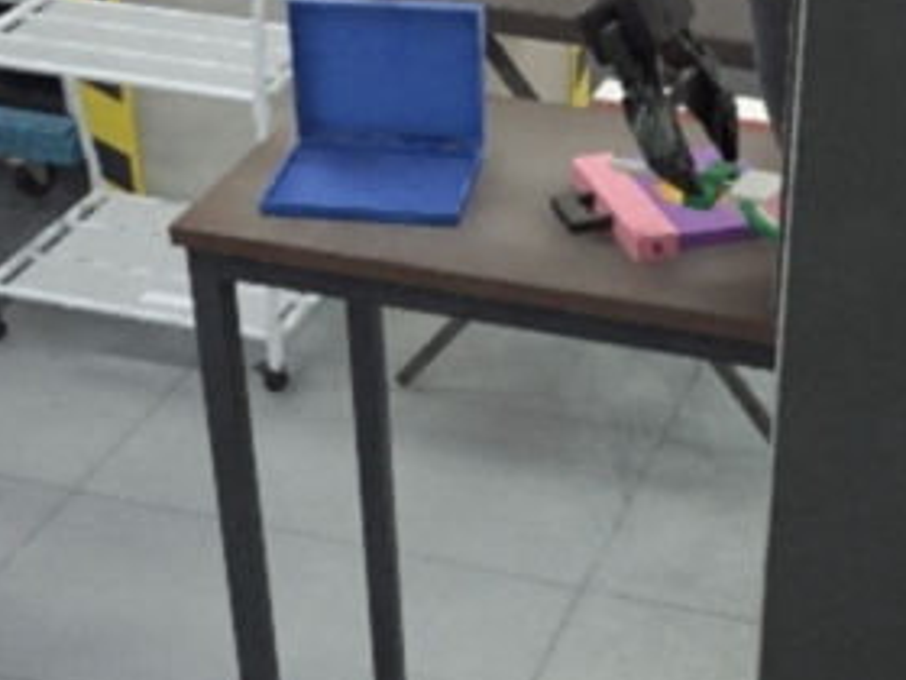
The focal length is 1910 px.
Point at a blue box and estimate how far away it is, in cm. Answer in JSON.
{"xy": [393, 66], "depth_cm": 165.8}
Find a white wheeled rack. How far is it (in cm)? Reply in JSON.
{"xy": [244, 59], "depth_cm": 296.6}
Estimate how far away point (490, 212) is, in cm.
160.1
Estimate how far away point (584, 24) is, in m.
1.418
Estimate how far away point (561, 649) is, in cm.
252.1
